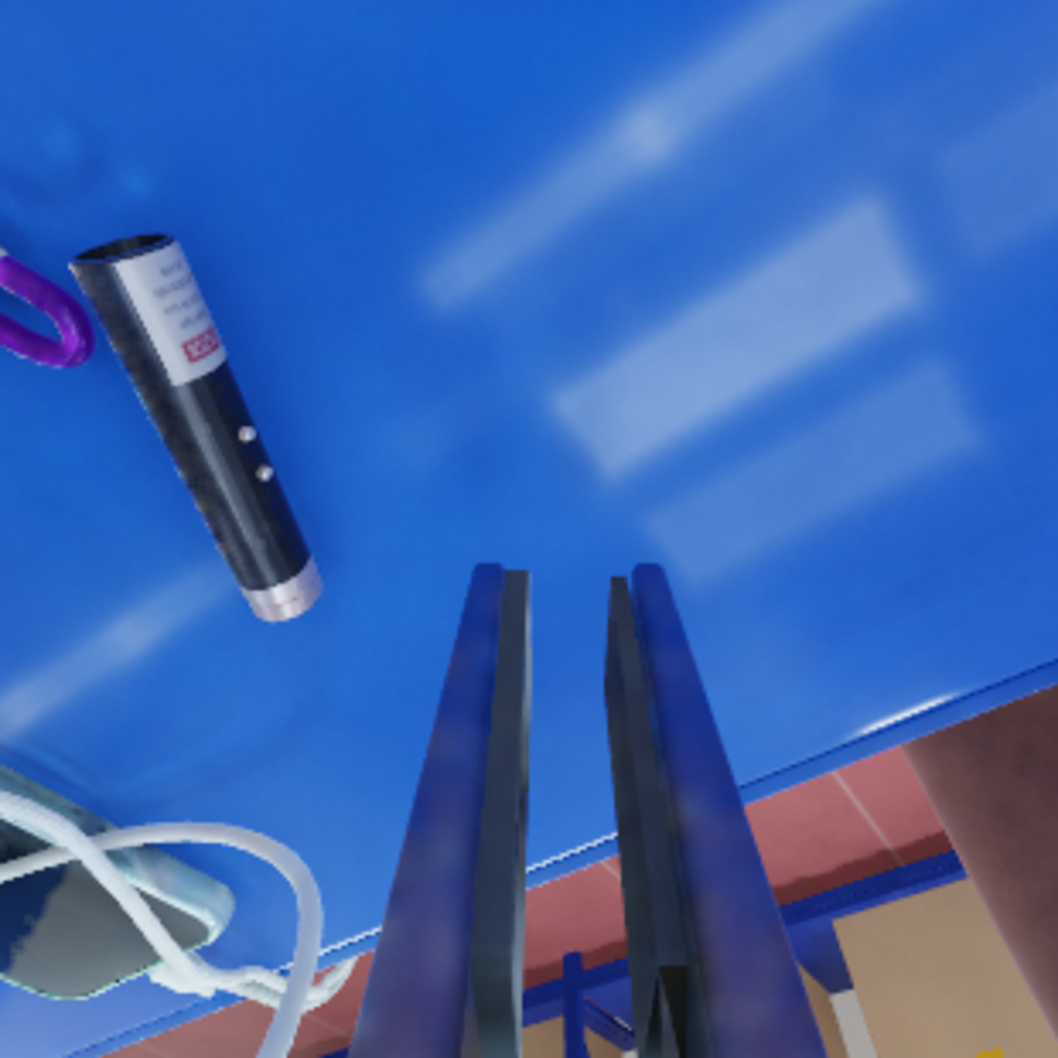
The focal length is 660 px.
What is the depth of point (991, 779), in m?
0.31
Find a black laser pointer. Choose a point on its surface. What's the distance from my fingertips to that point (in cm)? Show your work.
Where the fingertips would meet: at (567, 634), depth ≈ 8.7 cm
Black laser pointer: at (261, 551), depth ≈ 10.5 cm
Ahead = object depth − fingertip depth = 10.5 − 8.7 = 1.8 cm
Right of the fingertips ≈ -4.9 cm
Down from the fingertips ≈ -0.8 cm
Distance = √(ahead² + right² + down²) = √(1.8² + (-4.9)² + (-0.8)²) = 5.3 cm
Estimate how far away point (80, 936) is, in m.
0.17
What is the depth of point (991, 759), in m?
0.32
